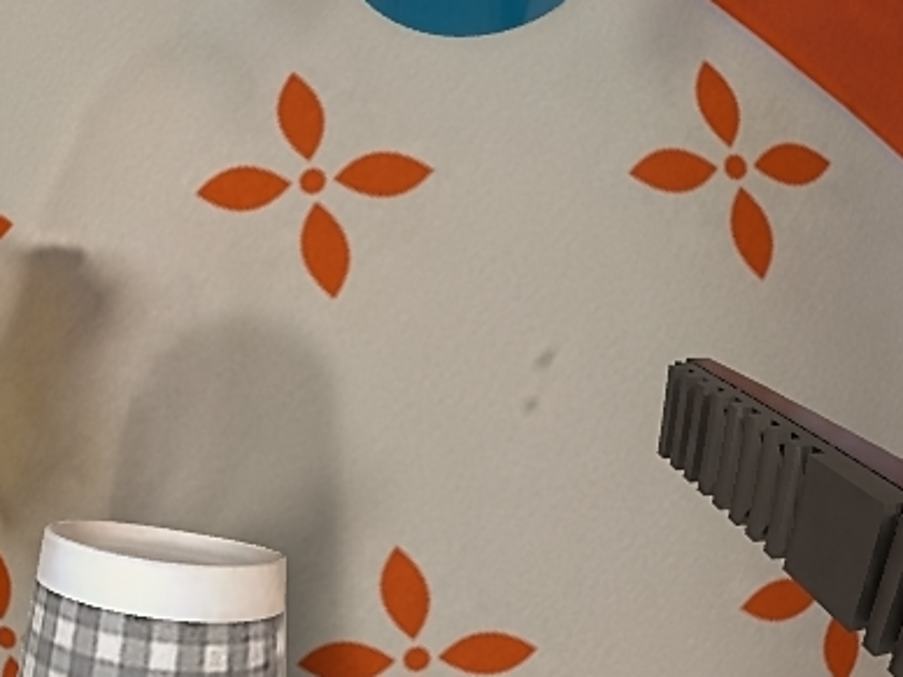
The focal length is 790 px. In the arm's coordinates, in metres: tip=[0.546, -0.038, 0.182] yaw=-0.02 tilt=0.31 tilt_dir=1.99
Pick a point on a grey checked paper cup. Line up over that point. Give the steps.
Grey checked paper cup: at (187, 643)
Where the gripper would land: (361, 391)
Gap right in the picture: about -0.029 m
Gap up in the picture: about -0.048 m
Picture right, in the arm's axes = (cos(yaw), sin(yaw)) = (cos(-0.02), sin(-0.02)) = (1.000, -0.020)
Picture up, in the arm's axes = (-sin(yaw), cos(yaw)) = (0.020, 1.000)
Move = gap right * picture right + gap up * picture up = -0.029 * (1.000, -0.020) + (-0.048) * (0.020, 1.000) = (-0.030, -0.047) m
New position = tip + move = (0.546, -0.038) + (-0.030, -0.047) = (0.516, -0.085) m
Distance to move = sqrt((-0.030)^2 + (-0.047)^2) = 0.056 m
Lined up already (within 0.02 m)? 0.056 >= 0.02, so no
